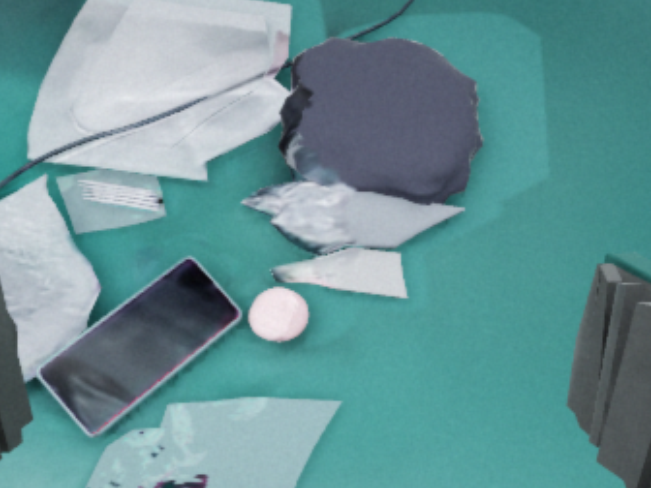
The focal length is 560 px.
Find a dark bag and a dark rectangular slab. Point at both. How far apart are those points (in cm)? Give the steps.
Dark bag: pixel (402, 138), depth ≈ 53.4 cm
Dark rectangular slab: pixel (138, 335), depth ≈ 47.4 cm
Difference across the image ≈ 30.0 cm
Depth difference = 53.4 − 47.4 = 6.0 cm
Total distance = √(difference across the image² + depth difference²) = √(30.0² + 6.0²) = 30.6 cm
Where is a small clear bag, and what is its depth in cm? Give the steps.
Pixel: (90, 210)
Opposite edges: (65, 206), (160, 188)
Apparent size = √((160 − 65)² + (206 − 188)²) = 97 px
Actual size ≈ 9.1 cm
Depth = focal length × actual size ÷ apparent size = 560 × 9.1 ÷ 97 = 52.5 cm
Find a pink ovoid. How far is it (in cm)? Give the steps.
Pixel: (276, 316)
Opposite edges: (250, 313), (308, 313)
Apparent size = 308 − 250 = 58 px
Actual size ≈ 5.0 cm
Depth = focal length × actual size ÷ apparent size = 560 × 5.0 ÷ 58 = 48.3 cm
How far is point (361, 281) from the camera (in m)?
0.519
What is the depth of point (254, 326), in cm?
48.6
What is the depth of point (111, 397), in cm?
45.9
